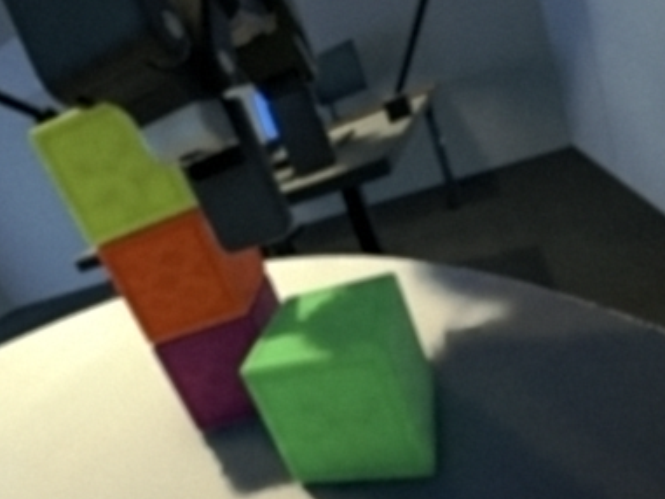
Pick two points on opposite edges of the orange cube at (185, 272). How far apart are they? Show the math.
Physical size ≈ 5.3 cm
Edges: (164, 218), (207, 325)
Size in pixels = √((207 − 164)² + (325 − 218)²) = 115 px
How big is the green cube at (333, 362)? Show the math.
Physical size ≈ 7.3 cm
Edges: (316, 289), (362, 479)
Size in pixels = √((362 − 316)² + (479 − 289)²) = 195 px
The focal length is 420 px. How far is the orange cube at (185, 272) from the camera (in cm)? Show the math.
Distance from the camera = focal length × physical size / size in pixels = 420 × 5.3 / 115 = 19.4 cm
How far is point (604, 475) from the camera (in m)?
0.121
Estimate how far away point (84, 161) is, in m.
0.174
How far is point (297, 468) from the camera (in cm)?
15.7
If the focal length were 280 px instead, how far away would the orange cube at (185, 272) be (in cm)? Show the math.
Distance from the camera = focal length × physical size / size in pixels = 280 × 5.3 / 115 = 12.9 cm
